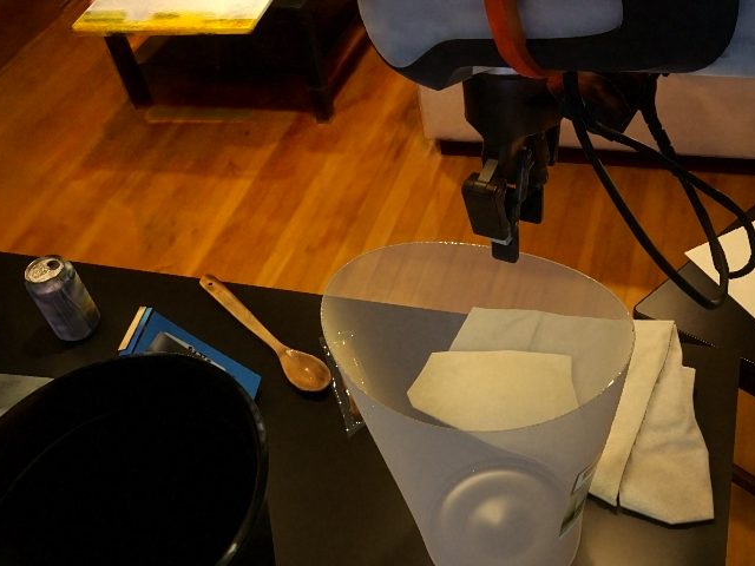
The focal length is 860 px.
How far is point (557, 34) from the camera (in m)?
0.34
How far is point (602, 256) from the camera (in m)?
2.20
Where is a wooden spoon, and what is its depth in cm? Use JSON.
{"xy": [302, 373], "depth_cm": 109.3}
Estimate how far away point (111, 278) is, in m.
1.30
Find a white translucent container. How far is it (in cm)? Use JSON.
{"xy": [471, 334], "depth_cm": 82.5}
